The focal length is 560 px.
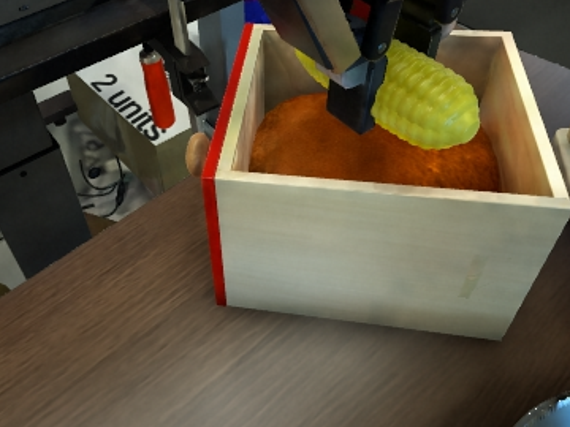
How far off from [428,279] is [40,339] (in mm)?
179

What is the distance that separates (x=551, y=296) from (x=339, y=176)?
4.82 inches

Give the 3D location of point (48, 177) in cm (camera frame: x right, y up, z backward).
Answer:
(-22.2, 3.2, -50.2)

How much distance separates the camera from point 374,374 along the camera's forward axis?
10.28 inches

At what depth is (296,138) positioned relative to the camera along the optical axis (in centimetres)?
26.8

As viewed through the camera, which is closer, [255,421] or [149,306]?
[255,421]

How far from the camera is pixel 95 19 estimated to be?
0.377 m

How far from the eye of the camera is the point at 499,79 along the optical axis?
0.905ft

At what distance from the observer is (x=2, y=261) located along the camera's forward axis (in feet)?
3.704

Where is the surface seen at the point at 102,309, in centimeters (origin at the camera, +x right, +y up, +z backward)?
(-9.1, -4.7, -27.5)

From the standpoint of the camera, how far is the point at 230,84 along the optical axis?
25.0cm

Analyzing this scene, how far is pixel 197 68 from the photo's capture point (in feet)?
1.304

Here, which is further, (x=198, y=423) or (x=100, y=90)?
(x=100, y=90)

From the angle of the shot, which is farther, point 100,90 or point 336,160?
point 100,90

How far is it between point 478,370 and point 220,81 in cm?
101.5

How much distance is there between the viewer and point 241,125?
233 millimetres

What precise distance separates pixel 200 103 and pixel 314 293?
0.701ft

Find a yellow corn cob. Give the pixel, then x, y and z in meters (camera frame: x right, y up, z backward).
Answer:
(445, 120), at (0.057, 0.034, -0.211)
